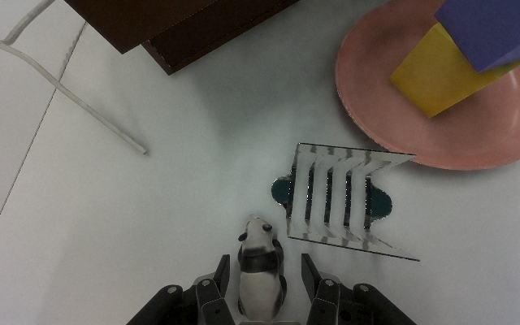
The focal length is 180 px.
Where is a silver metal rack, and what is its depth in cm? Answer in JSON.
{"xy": [383, 201], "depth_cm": 17.0}
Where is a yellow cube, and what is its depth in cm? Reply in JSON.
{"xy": [436, 87], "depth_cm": 15.9}
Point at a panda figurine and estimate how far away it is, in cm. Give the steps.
Location: (257, 234)
Endpoints: (239, 268), (280, 267)
Span in the image = √((280 − 239)² + (268 − 267)²) = 41 px
Physical span ≈ 3.4 cm
Depth = focal length × physical span / span in the image = 180 × 3.4 / 41 = 14.9 cm
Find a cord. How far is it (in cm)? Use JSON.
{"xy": [18, 31], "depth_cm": 22.0}
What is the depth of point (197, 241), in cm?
18.7
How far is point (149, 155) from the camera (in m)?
0.217
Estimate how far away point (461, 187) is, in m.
0.169
